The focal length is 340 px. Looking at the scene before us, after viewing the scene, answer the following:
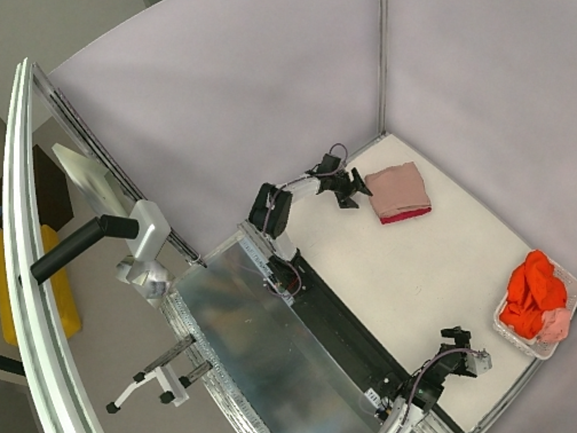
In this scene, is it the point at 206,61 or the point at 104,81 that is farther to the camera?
the point at 206,61

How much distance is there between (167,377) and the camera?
1020mm

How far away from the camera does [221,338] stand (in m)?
1.179

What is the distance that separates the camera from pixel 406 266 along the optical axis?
118.6 centimetres

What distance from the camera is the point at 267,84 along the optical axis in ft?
3.394

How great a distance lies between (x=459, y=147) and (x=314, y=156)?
611 millimetres

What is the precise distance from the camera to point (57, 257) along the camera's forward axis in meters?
0.230

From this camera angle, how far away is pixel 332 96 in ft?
4.117

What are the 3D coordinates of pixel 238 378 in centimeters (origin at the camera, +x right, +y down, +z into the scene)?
(-18.3, 56.3, 109.1)

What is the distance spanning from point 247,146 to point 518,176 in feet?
3.204

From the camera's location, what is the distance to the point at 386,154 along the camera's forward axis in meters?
1.470

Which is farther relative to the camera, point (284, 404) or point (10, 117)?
point (284, 404)

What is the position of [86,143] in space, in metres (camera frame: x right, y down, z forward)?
(-0.524, -0.188, 0.761)

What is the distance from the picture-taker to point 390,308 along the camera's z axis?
1.118 m

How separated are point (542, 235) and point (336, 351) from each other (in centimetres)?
90.1

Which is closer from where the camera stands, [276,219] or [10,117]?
[10,117]

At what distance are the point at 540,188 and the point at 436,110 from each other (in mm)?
501
